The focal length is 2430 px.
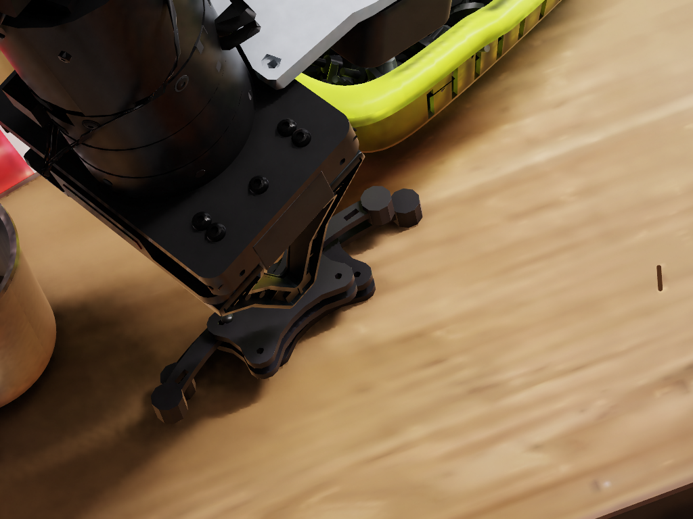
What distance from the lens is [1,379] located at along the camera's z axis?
835mm

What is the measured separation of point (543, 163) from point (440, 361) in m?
0.09

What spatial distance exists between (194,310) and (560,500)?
153 mm

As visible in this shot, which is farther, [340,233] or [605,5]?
[605,5]

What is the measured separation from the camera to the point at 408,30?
750mm

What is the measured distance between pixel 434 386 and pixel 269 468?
0.206ft

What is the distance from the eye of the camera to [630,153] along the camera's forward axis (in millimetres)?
872

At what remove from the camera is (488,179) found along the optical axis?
2.870ft

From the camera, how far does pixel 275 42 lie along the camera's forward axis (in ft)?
2.37

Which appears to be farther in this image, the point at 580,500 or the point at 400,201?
the point at 400,201

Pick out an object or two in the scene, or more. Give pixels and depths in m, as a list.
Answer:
- black linkage [269, 332]: 0.826 m

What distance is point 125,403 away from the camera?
2.766ft

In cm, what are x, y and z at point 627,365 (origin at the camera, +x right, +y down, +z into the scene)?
(9.5, 3.6, 82.1)

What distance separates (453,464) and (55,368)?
0.489ft

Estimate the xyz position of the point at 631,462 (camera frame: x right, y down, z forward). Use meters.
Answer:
(0.094, 0.067, 0.800)

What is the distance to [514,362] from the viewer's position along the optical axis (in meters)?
0.83

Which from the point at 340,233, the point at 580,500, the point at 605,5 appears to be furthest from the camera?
the point at 605,5

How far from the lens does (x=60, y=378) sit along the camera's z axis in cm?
85.3
